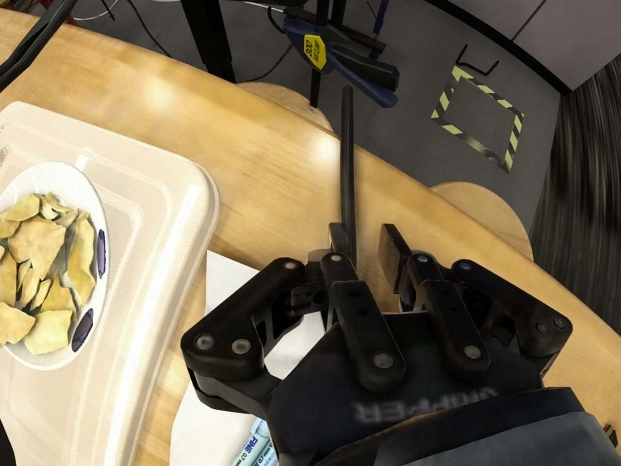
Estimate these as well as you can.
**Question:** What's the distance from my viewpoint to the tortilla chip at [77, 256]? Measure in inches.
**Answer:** Roughly 6.0 inches from the viewpoint.

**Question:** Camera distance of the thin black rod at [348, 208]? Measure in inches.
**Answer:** I'd say 7.3 inches.

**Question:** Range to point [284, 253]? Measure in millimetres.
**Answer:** The depth is 187 millimetres.

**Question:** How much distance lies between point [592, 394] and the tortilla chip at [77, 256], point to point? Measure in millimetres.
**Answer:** About 427 millimetres apart.

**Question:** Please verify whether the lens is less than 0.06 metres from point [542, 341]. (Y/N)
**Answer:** N

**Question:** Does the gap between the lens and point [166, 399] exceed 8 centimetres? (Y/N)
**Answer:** Y

